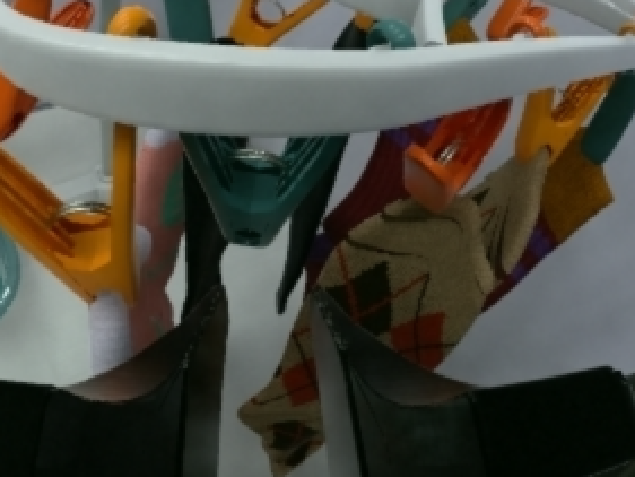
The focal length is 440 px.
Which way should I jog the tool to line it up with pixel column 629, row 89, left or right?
right

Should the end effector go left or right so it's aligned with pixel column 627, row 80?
right

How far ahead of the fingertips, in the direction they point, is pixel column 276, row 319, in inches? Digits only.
7.8

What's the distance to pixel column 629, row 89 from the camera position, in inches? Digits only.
5.4

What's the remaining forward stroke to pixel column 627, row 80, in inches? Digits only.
2.0

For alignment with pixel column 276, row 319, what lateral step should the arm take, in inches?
0.1 to the right

